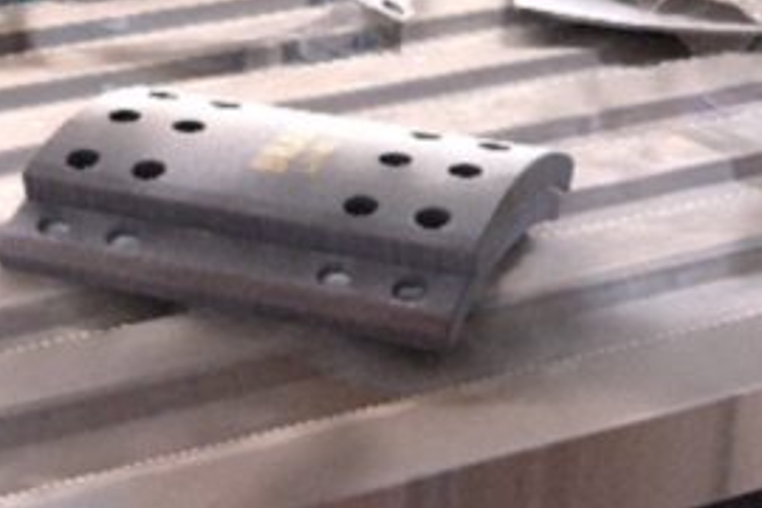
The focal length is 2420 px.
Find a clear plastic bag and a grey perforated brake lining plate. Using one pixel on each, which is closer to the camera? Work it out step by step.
Clear plastic bag: pixel (706, 7), depth ≈ 119.2 cm
Grey perforated brake lining plate: pixel (379, 170), depth ≈ 99.4 cm
Depths: 99.4 < 119.2
Answer: grey perforated brake lining plate
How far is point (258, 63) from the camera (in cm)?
128.5
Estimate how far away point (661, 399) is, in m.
0.905
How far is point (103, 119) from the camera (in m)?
1.047
